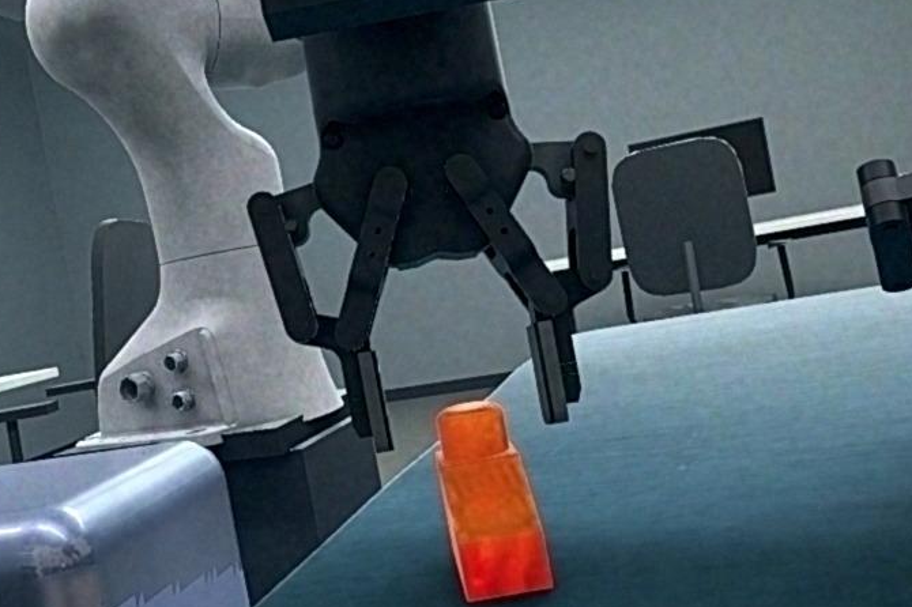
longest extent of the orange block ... 71 millimetres.
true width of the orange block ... 31 millimetres.
